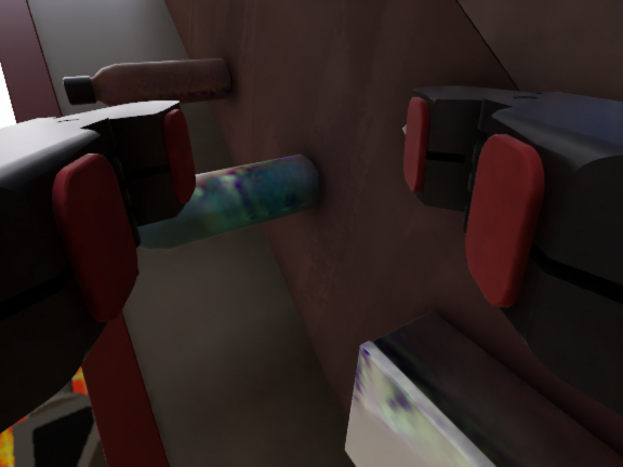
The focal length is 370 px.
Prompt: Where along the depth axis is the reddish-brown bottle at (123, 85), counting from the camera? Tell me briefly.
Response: Approximately 32.0 cm.

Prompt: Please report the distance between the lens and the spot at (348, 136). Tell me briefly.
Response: Estimated at 24.4 cm.

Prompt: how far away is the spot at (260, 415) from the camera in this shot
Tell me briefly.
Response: Looks like 33.9 cm.

